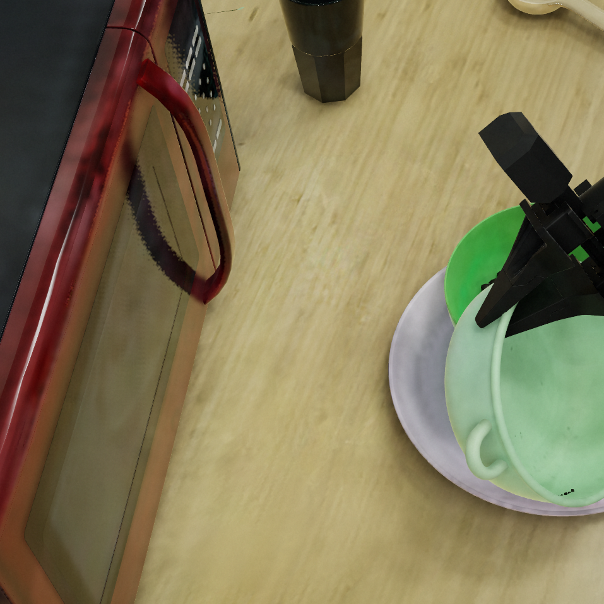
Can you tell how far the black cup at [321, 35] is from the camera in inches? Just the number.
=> 48.5
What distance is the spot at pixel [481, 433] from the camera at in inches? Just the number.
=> 34.9
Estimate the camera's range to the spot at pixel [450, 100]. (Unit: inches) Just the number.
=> 51.3
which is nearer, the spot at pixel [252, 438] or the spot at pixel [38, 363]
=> spot at pixel [38, 363]
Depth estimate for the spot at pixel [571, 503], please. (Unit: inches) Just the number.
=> 36.4
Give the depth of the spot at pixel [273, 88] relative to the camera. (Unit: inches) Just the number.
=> 52.4
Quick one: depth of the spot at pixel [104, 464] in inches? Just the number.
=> 37.0
